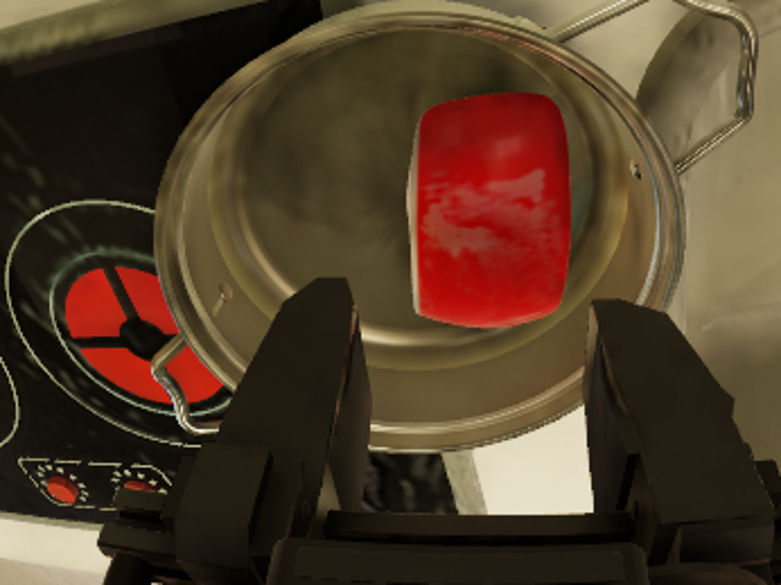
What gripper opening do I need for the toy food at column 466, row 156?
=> 2.8 cm
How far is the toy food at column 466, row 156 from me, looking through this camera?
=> 11.9 cm
